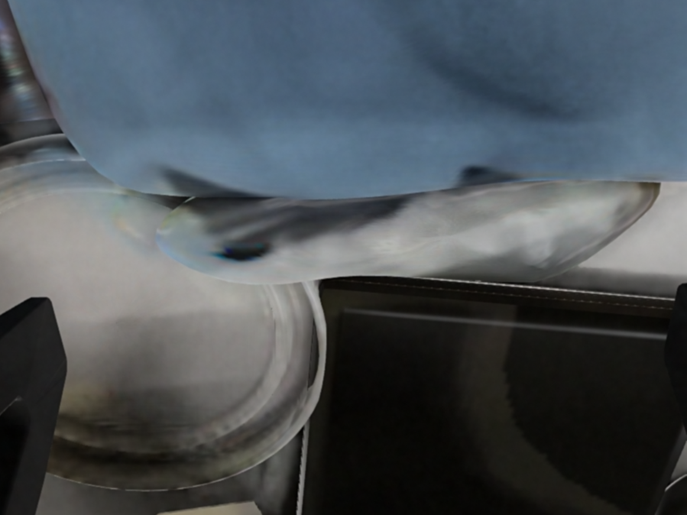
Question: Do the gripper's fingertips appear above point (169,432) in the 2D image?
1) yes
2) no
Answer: 1

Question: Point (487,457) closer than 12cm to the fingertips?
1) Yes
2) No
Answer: 1

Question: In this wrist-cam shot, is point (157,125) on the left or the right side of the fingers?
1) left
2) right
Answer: 1

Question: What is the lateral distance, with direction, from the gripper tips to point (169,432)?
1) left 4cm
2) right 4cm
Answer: 1

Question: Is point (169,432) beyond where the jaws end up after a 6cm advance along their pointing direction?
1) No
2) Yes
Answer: 1

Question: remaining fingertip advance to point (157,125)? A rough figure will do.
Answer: 2cm

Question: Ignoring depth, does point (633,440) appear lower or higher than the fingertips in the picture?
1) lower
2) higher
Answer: 1

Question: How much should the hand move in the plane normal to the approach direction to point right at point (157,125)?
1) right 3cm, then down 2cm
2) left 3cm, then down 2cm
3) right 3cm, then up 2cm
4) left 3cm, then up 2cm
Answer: 4

